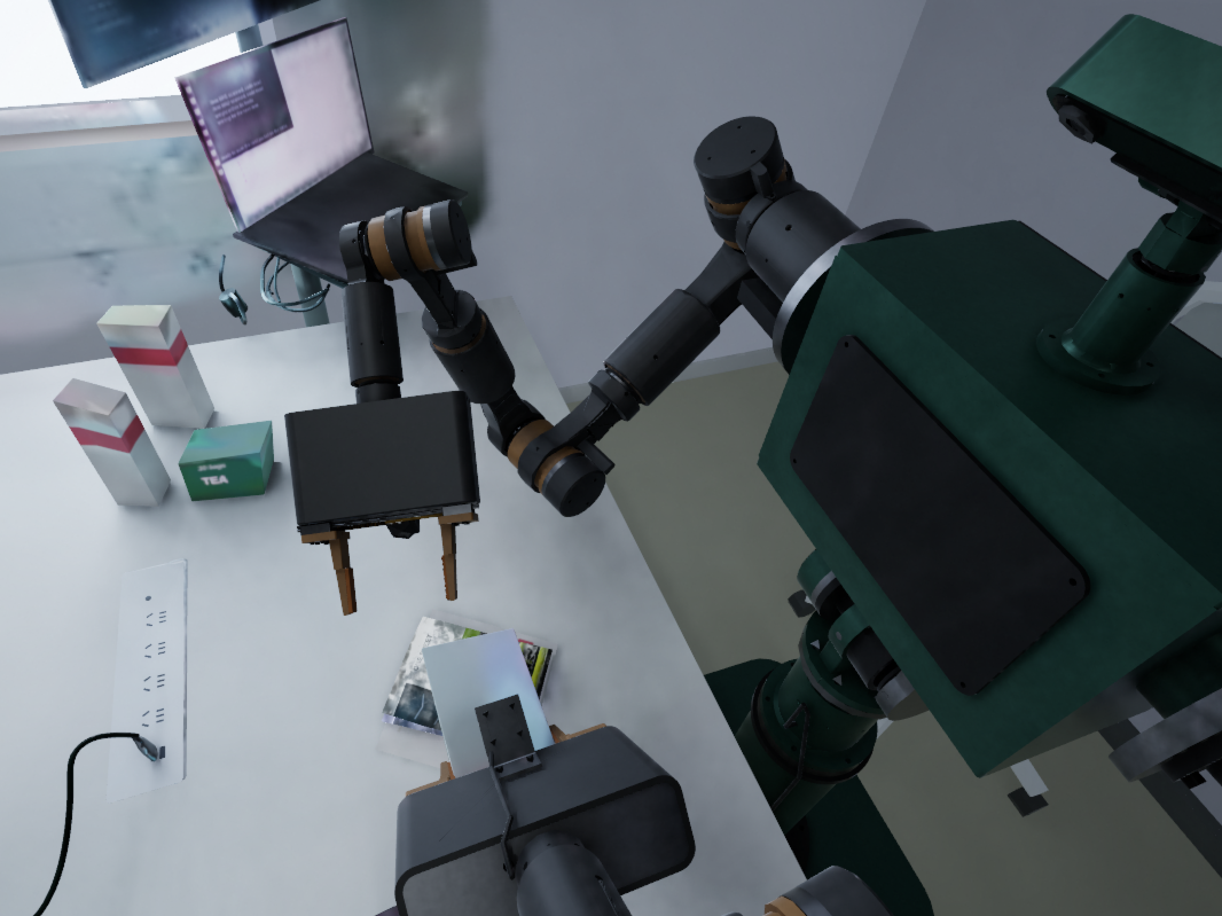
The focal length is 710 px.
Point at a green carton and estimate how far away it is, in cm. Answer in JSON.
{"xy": [224, 448], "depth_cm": 92.5}
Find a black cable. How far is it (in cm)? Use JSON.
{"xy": [146, 744], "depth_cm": 71.6}
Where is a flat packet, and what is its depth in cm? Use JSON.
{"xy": [430, 748], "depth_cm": 75.5}
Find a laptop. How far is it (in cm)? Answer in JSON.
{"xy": [280, 95], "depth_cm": 115.1}
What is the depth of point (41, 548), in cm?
90.0
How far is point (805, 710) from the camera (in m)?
0.763
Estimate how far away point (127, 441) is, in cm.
87.1
